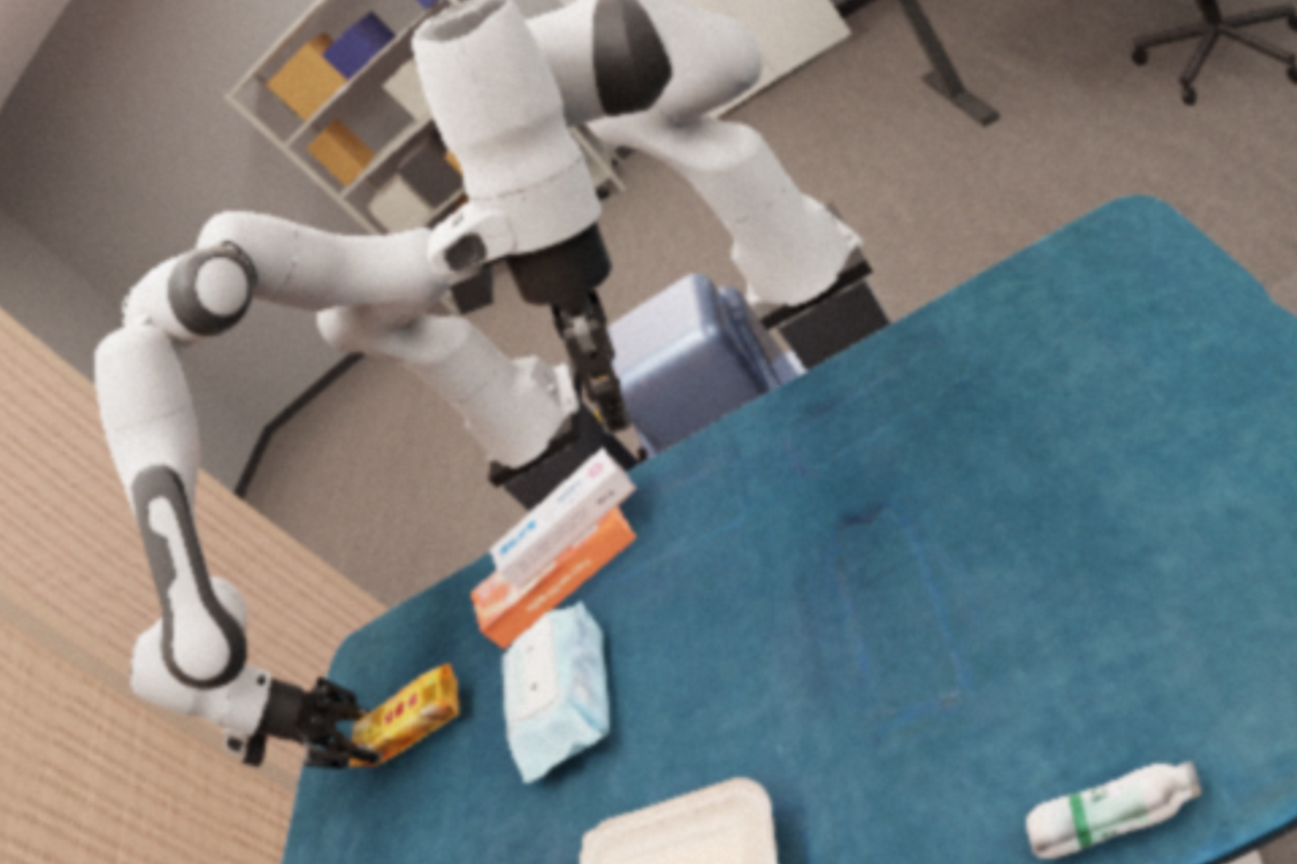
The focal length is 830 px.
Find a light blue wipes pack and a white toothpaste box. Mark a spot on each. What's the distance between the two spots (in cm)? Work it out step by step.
Light blue wipes pack: pixel (556, 681), depth ≈ 84.0 cm
White toothpaste box: pixel (591, 502), depth ≈ 99.0 cm
Difference across the image ≈ 19.8 cm
Depth difference = 99.0 - 84.0 = 15.0 cm
Straight-line distance = sqrt(difference across the image^2 + depth difference^2) = sqrt(19.8^2 + 15.0^2) = 24.8 cm
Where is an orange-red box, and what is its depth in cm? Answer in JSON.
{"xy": [502, 610], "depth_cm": 103.5}
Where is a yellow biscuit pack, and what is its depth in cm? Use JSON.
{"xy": [412, 702], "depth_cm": 103.0}
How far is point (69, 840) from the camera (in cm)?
116.3
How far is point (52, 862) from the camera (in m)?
1.125
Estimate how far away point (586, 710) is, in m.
0.824
